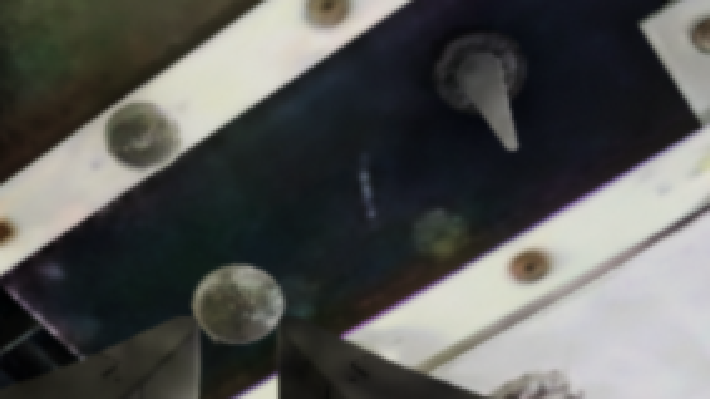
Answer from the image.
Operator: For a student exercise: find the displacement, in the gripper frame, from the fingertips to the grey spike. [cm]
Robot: 4.5 centimeters right / 3.9 centimeters up / 3.6 centimeters forward
